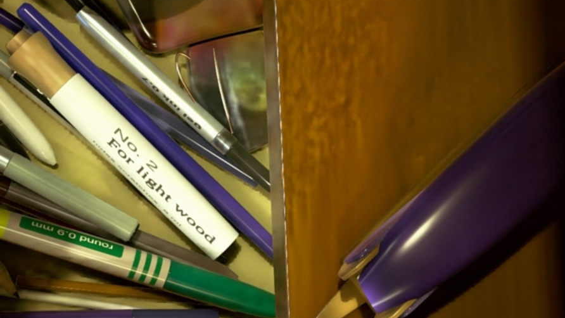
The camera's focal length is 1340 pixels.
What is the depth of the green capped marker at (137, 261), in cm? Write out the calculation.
Real size ≈ 1.2 cm
Opposite edges: (132, 279), (141, 250)
Size in pixels = √((141 − 132)² + (279 − 250)²) = 30 px
Distance = focal length × real size / size in pixels = 1340 × 1.2 / 30 = 53.6 cm
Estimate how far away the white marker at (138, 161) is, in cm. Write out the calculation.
Real size ≈ 9.2 cm
Opposite edges: (62, 86), (227, 248)
Size in pixels = √((227 − 62)² + (248 − 86)²) = 231 px
Distance = focal length × real size / size in pixels = 1340 × 9.2 / 231 = 53.4 cm
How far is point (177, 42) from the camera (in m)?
0.560
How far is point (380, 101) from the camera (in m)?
0.466
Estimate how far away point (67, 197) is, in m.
0.521
